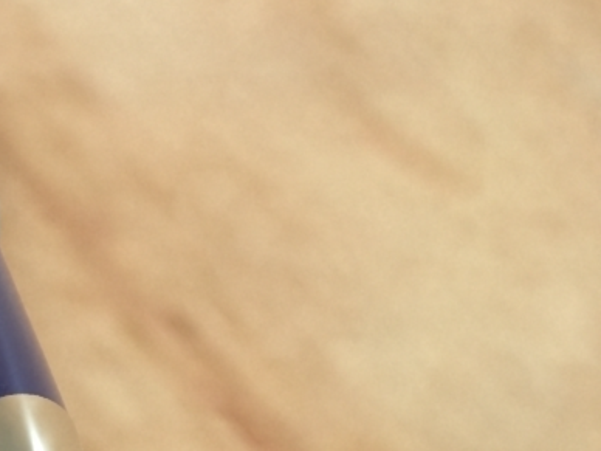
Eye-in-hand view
The spot at pixel (44, 411) to the spot at pixel (11, 382), how far? Use inches. Answer: 0.2
Less than 2.3in from the camera: is that where the spot at pixel (11, 382) is? Answer: no
Tell me if the spot at pixel (30, 409) is nearer to the camera than 2.4in. Answer: no
The spot at pixel (24, 313): less than 3in from camera? Answer: no
what's the real distance the spot at pixel (2, 338) to the spot at pixel (0, 386)
Use inches. Answer: 0.4
What depth does the camera see the spot at pixel (2, 338) at? Use inches. Answer: 5.3
